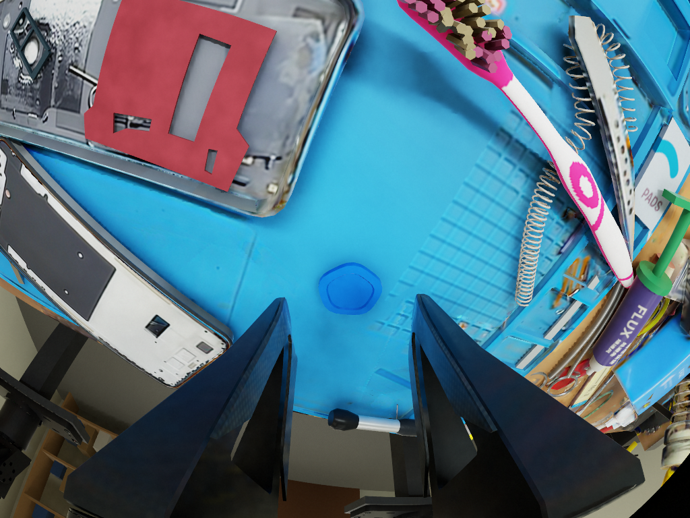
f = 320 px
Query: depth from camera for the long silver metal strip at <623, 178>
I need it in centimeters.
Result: 9.3 cm
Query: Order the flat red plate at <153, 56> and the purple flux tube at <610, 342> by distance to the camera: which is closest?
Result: the flat red plate
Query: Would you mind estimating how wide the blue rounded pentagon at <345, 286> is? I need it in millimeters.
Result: 26 mm
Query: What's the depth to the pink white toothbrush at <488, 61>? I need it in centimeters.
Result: 5.8 cm
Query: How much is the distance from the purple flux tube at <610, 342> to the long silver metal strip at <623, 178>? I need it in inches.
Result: 4.4 in
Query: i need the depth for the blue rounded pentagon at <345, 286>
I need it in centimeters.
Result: 12.9 cm
